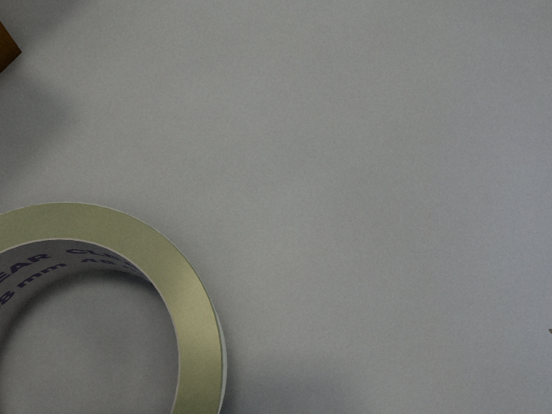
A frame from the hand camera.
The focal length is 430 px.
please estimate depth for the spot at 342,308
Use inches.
7.0 inches
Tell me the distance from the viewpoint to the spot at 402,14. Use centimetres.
23.0 centimetres
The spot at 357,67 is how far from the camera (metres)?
0.217 metres
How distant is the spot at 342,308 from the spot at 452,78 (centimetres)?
12.4 centimetres
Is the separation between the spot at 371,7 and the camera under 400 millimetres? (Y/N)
Y
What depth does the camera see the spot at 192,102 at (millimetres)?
203 millimetres
